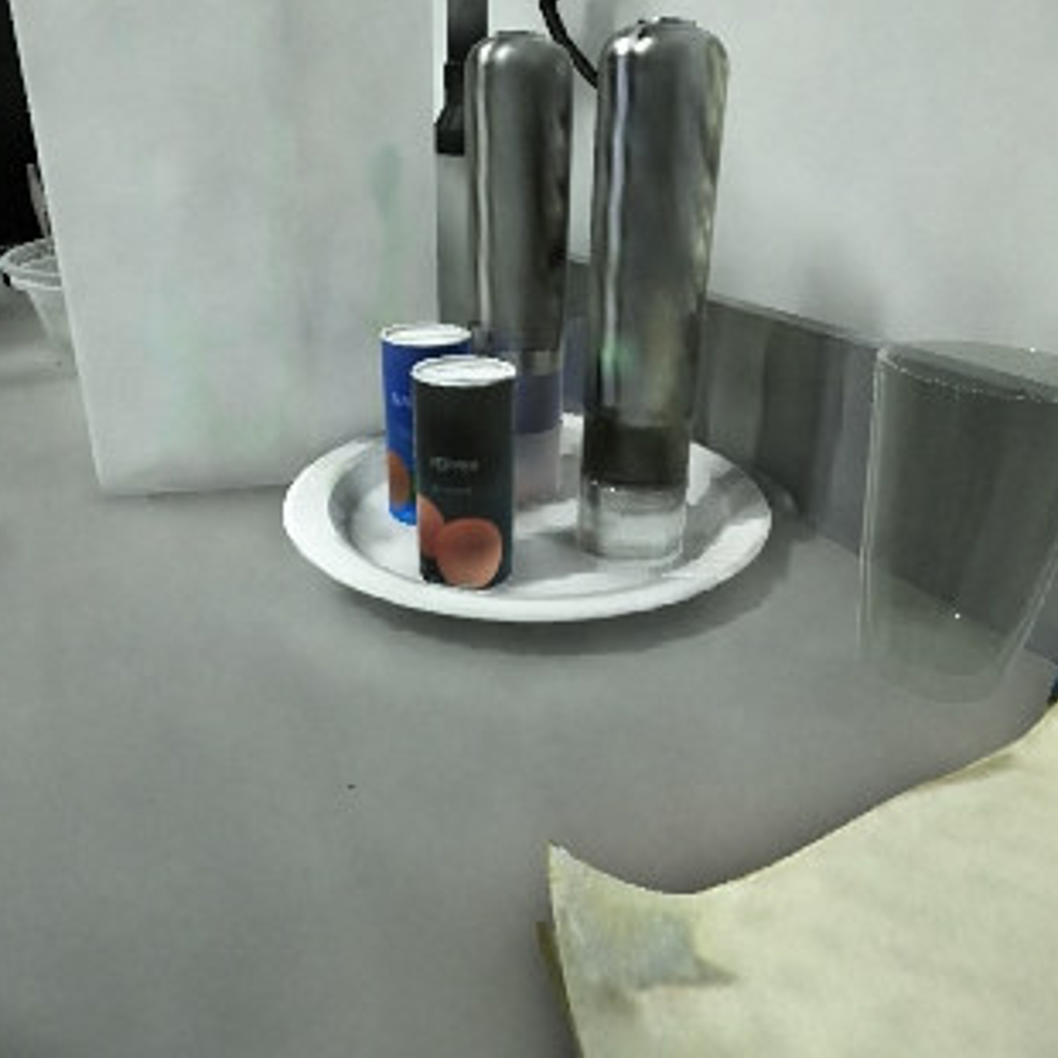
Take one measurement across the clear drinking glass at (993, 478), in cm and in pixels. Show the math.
Actual size ≈ 12.7 cm
Opposite edges: (975, 702), (1005, 345)
Size in the image = √((1005 - 975)² + (702 - 345)²) = 358 px
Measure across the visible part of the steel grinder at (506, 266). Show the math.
Actual size ≈ 4.6 cm
Opposite edges: (468, 266), (565, 266)
Size in the image = 565 - 468 = 97 px
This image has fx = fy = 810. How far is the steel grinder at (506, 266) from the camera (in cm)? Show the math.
Depth = focal length · actual size / size in the image = 810 · 4.6 / 97 = 38.4 cm
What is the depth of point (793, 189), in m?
0.41
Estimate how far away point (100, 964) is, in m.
0.18
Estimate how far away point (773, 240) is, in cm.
42.5
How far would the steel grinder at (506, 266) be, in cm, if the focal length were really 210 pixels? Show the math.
Depth = focal length · actual size / size in the image = 210 · 4.6 / 97 = 10.0 cm
